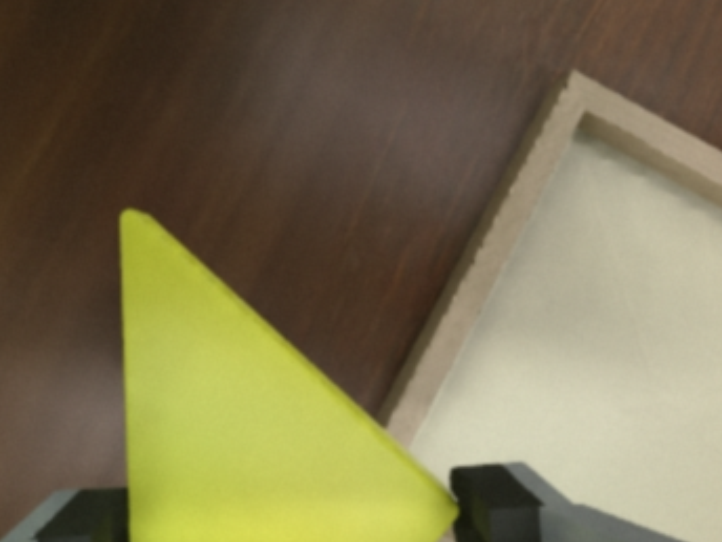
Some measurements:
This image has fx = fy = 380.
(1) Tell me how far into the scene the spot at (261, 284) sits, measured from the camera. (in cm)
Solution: The range from the camera to the spot at (261, 284) is 12.5cm.
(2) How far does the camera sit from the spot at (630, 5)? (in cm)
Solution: From the lens, the spot at (630, 5) is about 15.0cm away.
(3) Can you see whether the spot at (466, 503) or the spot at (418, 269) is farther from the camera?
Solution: Of the spot at (466, 503) and the spot at (418, 269), the one farther from the camera is the spot at (418, 269).
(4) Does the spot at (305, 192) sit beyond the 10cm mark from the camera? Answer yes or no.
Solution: yes
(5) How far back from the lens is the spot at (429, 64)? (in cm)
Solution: The spot at (429, 64) is at a depth of 13.7cm.
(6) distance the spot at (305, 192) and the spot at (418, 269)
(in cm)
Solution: The distance separating the spot at (305, 192) and the spot at (418, 269) is roughly 4.7cm.
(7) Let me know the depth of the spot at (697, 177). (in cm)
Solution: Seen from the camera, the spot at (697, 177) lies at a depth of 14.1cm.
